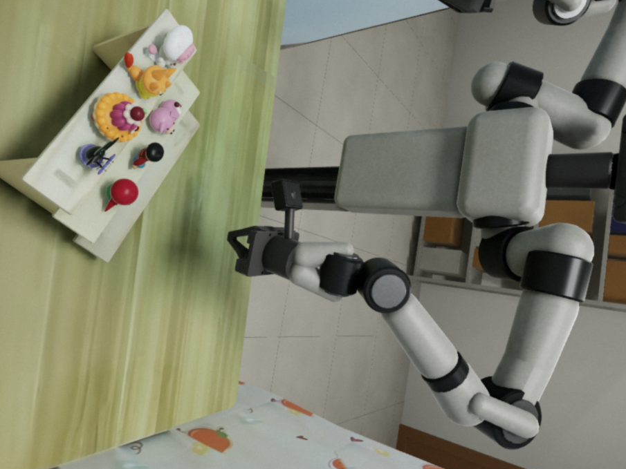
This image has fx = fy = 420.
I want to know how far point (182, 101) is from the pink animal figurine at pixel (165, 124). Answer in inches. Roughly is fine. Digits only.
3
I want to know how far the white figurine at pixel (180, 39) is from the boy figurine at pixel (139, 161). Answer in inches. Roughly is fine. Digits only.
7
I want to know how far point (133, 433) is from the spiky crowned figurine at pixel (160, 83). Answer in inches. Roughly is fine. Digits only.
24
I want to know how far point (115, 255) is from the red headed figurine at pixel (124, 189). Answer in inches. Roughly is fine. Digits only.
8
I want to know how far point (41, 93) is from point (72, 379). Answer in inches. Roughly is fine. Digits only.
17
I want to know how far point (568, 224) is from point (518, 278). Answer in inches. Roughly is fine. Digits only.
5
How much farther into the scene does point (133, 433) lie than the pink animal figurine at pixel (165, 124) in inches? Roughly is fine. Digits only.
6
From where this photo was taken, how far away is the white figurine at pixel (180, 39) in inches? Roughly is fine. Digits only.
21
